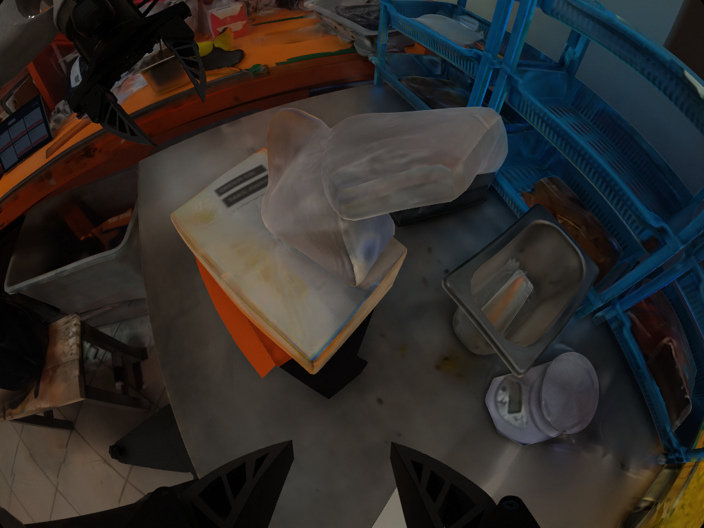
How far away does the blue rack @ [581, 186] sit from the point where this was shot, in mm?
About 410mm.
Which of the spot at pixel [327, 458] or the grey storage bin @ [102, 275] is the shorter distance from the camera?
The spot at pixel [327, 458] is the nearer one.
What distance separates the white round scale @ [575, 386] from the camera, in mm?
259mm.
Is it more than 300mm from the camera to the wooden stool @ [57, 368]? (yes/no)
yes
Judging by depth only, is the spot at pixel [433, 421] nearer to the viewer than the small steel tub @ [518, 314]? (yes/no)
yes
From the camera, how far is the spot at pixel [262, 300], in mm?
About 195mm from the camera.
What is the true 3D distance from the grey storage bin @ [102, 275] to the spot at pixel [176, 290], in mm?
Around 864mm, point to point.
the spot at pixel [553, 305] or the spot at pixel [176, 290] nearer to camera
Going with the spot at pixel [553, 305].
